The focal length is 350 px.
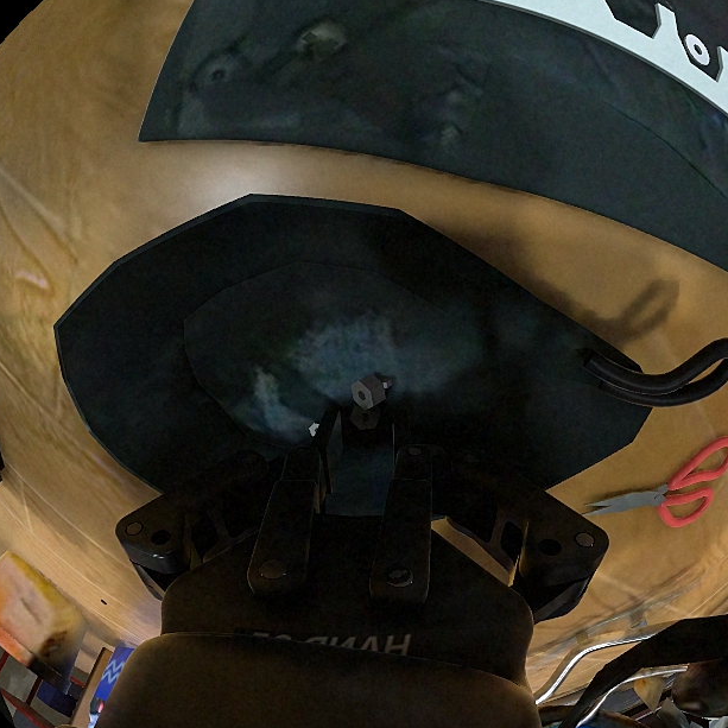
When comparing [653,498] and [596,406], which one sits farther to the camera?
[653,498]

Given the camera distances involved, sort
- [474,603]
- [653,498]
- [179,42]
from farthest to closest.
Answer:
[653,498] → [179,42] → [474,603]

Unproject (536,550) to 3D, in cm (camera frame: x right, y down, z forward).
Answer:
(3.9, 4.3, 6.6)

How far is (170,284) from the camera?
0.437ft

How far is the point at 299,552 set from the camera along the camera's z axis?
0.221 feet

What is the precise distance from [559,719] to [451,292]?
0.834m

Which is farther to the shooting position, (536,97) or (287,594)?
(536,97)

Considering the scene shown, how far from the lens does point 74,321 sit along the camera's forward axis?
0.376ft

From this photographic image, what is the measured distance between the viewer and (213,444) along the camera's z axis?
0.168m

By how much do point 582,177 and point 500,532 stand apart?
0.467 ft

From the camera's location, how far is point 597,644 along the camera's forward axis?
22.8 centimetres

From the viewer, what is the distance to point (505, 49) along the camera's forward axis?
3.80 inches

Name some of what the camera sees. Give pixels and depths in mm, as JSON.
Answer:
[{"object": "bicycle", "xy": [599, 713], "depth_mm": 308}, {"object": "red handled scissors", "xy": [650, 498], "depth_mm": 181}, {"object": "bent metal bar", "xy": [555, 683], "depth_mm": 233}, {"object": "orange container", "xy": [75, 619], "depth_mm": 374}, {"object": "steel nut", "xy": [364, 387], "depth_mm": 152}, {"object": "black mat", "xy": [252, 24], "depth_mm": 98}]

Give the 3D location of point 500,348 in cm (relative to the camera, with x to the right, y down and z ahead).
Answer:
(6.3, -0.7, 15.3)

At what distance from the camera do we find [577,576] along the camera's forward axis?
62 millimetres

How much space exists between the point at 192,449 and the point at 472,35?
0.754ft

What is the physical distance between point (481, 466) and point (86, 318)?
166 millimetres

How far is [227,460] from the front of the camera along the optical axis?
0.110 meters
